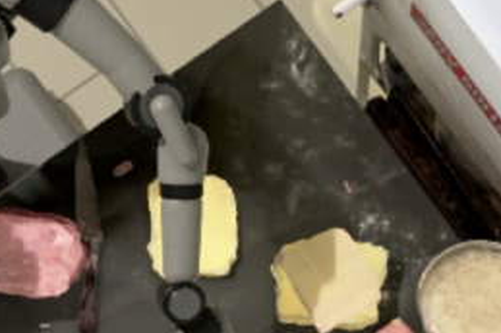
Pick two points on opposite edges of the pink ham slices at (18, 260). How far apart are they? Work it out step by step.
True size ≈ 11.2 cm
Edges: (16, 293), (22, 220)
Size in the image = √((22 − 16)² + (293 − 220)²) = 73 px
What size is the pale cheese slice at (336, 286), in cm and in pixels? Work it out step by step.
True size ≈ 13.5 cm
Edges: (308, 240), (353, 315)
Size in the image = √((353 − 308)² + (315 − 240)²) = 87 px
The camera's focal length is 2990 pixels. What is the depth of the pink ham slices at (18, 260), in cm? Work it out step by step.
Distance = focal length × true size / size in the image = 2990 × 11.2 / 73 = 458.7 cm
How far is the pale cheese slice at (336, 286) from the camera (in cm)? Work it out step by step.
Distance = focal length × true size / size in the image = 2990 × 13.5 / 87 = 464.0 cm
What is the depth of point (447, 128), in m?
4.90
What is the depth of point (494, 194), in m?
5.01
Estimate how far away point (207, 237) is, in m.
4.56
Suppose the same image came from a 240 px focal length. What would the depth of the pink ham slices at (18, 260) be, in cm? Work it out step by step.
Distance = focal length × true size / size in the image = 240 × 11.2 / 73 = 36.8 cm
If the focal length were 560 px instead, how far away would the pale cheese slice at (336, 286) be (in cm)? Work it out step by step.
Distance = focal length × true size / size in the image = 560 × 13.5 / 87 = 86.9 cm
